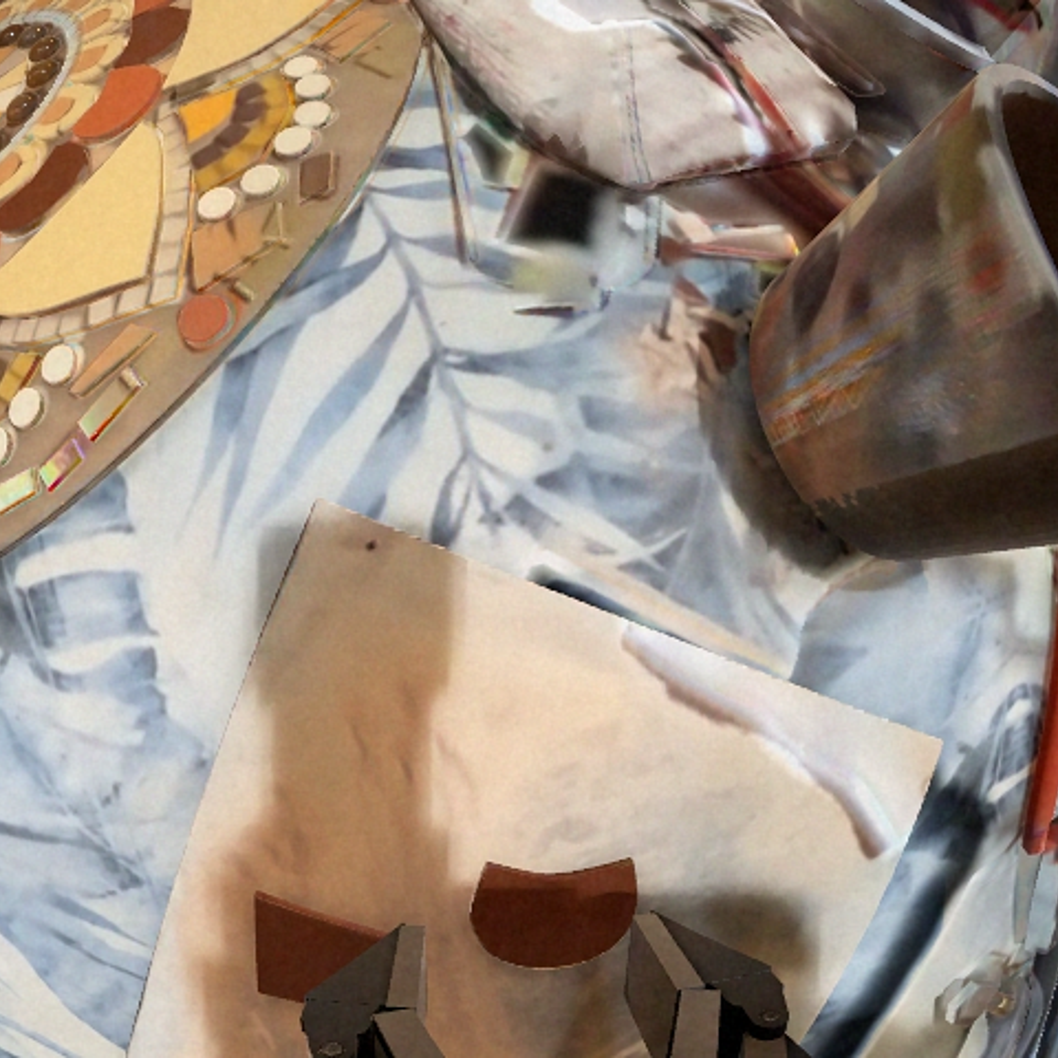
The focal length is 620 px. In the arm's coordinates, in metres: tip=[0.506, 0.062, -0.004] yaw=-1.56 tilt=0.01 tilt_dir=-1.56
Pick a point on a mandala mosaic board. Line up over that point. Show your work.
Mandala mosaic board: pixel (42, 411)
Going straight down, the gripper lands at: (521, 931)
Offset right in the image ≈ -0.154 m
Offset up in the image ≈ 0.154 m
Image right, in the arm's axes = (cos(yaw), sin(yaw)) = (cos(-1.56), sin(-1.56)) = (0.011, -1.000)
Image up, in the arm's axes = (-sin(yaw), cos(yaw)) = (1.000, 0.011)
Move = offset right × image right + offset up × image up = -0.154 × (0.011, -1.000) + 0.154 × (1.000, 0.011) = (0.152, 0.156) m
Goal = tip + move = (0.506, 0.062) + (0.152, 0.156) = (0.658, 0.218) m
Length of the move = √(0.152² + 0.156²) = 0.218 m
Lined up already (within 0.02 m)? 0.218 ≥ 0.02, so no
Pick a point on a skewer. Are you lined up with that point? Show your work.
Skewer: pixel (446, 109)
Going straight down, the gripper lands at: (521, 931)
Offset right in the image ≈ -0.021 m
Offset up in the image ≈ 0.269 m
Image right, in the arm's axes = (cos(yaw), sin(yaw)) = (cos(-1.56), sin(-1.56)) = (0.011, -1.000)
Image up, in the arm's axes = (-sin(yaw), cos(yaw)) = (1.000, 0.011)
Move = offset right × image right + offset up × image up = -0.021 × (0.011, -1.000) + 0.269 × (1.000, 0.011) = (0.269, 0.024) m
Goal = tip + move = (0.506, 0.062) + (0.269, 0.024) = (0.775, 0.086) m
Length of the move = √(0.269² + 0.024²) = 0.270 m
Lined up (within 0.02 m)? 0.270 ≥ 0.02, so no
